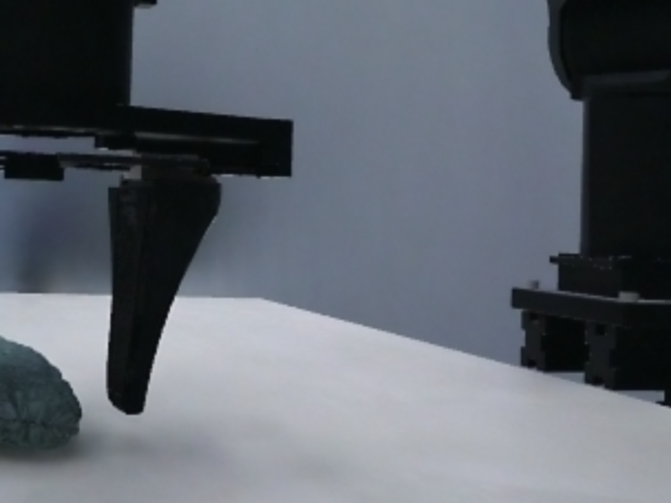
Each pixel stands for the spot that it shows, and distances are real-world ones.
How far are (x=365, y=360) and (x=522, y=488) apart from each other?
0.32 m

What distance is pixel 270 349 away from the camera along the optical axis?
714mm

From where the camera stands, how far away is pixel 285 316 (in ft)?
3.21

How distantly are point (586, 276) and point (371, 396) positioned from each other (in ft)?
0.54

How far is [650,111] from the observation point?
0.61m

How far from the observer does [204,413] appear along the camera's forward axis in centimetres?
46.6

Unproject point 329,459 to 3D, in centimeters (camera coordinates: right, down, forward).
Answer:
(-0.2, 6.4, 38.5)

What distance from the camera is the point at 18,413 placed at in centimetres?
36.8

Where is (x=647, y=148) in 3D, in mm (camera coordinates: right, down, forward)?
(156, -51, 613)

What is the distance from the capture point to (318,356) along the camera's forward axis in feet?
2.26

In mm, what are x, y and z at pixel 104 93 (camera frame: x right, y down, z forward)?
(-68, -47, 361)

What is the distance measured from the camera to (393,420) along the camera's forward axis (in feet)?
1.54

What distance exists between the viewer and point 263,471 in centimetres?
36.4

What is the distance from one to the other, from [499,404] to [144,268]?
0.673ft

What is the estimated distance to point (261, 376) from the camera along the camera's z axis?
58.8 cm
